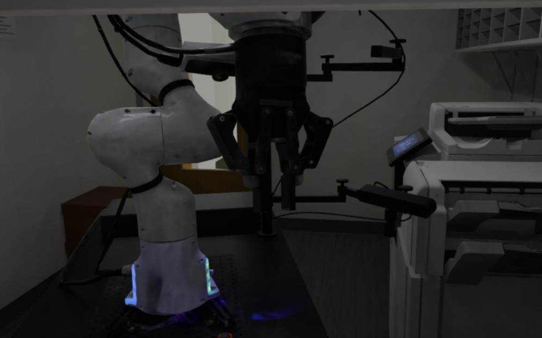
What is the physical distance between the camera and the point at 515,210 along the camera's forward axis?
117.9cm

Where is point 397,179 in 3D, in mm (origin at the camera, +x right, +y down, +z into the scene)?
(543, 45, 2069)

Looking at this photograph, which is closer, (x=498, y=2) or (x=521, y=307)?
(x=498, y=2)

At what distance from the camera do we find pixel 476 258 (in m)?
1.094

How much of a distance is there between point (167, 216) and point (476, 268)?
0.763 meters

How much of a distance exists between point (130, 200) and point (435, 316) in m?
0.999

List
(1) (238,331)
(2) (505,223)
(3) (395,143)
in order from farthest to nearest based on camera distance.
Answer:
(3) (395,143) → (2) (505,223) → (1) (238,331)

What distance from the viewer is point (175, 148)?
0.892 m

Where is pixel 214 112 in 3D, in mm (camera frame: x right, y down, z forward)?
(-106, -106, 924)

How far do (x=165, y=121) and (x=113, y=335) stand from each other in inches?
16.32

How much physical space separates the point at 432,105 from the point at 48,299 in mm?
1602

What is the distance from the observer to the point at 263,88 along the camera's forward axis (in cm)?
49.5

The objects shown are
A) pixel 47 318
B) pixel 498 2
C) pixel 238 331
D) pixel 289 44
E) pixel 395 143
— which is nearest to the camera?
pixel 498 2

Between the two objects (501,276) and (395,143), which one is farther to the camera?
(395,143)

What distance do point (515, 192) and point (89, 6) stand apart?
1405 millimetres

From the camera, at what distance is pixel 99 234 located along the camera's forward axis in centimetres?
154.8

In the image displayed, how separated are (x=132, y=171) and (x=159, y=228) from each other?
11.7 centimetres

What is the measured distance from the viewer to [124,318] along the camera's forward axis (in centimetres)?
93.6

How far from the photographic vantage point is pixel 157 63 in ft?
2.961

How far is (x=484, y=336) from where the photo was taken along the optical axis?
4.347ft

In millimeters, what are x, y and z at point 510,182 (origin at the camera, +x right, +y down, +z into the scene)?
(668, 37, 1336)

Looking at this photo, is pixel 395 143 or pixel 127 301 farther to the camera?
pixel 395 143

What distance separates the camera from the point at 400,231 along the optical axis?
5.384 feet
